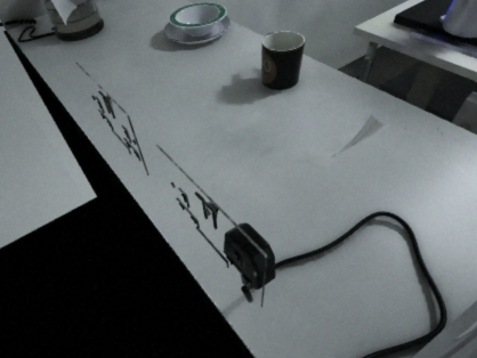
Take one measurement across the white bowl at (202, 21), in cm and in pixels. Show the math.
True size ≈ 15.3 cm
Edges: (168, 19), (221, 19)
Size in the image = 221 − 168 = 53 px
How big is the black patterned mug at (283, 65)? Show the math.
True size ≈ 12.8 cm
Edges: (283, 30), (283, 89)
Size in the image = 89 − 30 = 59 px
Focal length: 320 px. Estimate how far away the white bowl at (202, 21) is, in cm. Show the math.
Depth = focal length × true size ÷ size in the image = 320 × 15.3 ÷ 53 = 92.4 cm
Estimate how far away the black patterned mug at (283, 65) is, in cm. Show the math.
Depth = focal length × true size ÷ size in the image = 320 × 12.8 ÷ 59 = 69.4 cm
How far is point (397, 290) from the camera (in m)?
0.430
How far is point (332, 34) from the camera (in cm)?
211.4
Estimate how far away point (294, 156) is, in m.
0.603
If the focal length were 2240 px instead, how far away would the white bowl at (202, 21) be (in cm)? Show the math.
Depth = focal length × true size ÷ size in the image = 2240 × 15.3 ÷ 53 = 646.6 cm
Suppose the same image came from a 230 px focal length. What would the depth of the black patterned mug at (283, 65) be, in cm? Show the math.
Depth = focal length × true size ÷ size in the image = 230 × 12.8 ÷ 59 = 49.9 cm
